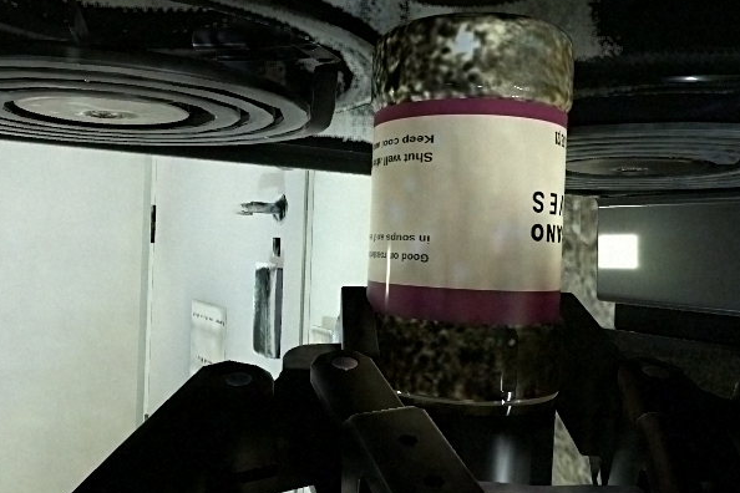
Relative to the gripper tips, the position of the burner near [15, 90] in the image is higher.
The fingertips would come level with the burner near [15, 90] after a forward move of 1.4 in.
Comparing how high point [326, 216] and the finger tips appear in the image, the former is higher.
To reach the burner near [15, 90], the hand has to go left.
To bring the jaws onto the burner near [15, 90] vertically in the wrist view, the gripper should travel 2.1 in up.
